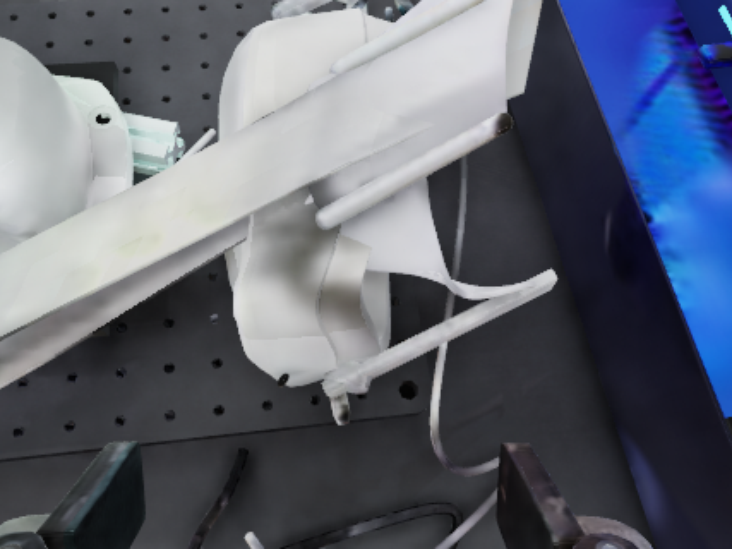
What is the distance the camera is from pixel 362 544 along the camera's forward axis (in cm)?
30.7

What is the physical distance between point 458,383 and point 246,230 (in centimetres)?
15.7

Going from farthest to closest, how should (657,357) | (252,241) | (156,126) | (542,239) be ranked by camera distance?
(542,239) > (156,126) > (657,357) > (252,241)

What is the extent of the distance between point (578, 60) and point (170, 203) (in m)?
0.225

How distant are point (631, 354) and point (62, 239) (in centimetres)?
27.2

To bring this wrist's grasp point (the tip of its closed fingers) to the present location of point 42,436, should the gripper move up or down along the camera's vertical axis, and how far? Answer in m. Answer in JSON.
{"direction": "down", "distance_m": 0.036}

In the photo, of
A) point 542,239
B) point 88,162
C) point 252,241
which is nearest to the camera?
point 252,241

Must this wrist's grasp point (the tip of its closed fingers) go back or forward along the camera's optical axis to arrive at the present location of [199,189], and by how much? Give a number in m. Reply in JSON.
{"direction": "forward", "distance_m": 0.083}

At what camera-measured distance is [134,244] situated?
230 millimetres

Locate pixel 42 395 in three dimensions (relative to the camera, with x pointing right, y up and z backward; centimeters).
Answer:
(-17.0, -6.3, -31.0)

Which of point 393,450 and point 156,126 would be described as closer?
point 393,450

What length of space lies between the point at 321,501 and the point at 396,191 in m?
0.166

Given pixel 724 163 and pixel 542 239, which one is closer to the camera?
pixel 724 163

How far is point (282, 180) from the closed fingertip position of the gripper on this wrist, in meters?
0.125

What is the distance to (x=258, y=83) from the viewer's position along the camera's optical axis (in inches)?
10.52

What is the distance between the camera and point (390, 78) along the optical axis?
0.276 metres

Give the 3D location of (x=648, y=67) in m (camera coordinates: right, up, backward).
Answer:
(0.148, 0.108, -0.322)

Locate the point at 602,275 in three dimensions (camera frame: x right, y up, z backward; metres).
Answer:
(0.127, 0.000, -0.330)

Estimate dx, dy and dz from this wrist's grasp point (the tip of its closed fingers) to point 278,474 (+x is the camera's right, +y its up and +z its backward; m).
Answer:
(-0.034, -0.058, -0.158)

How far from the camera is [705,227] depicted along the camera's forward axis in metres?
0.288

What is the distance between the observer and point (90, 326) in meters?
0.242

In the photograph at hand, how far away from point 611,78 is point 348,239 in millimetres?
169

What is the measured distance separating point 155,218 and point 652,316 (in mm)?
229

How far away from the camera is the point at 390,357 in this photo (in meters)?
0.269

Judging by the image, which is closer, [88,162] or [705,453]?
[705,453]

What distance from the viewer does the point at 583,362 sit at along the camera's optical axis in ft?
1.159

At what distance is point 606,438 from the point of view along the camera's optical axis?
0.338 meters
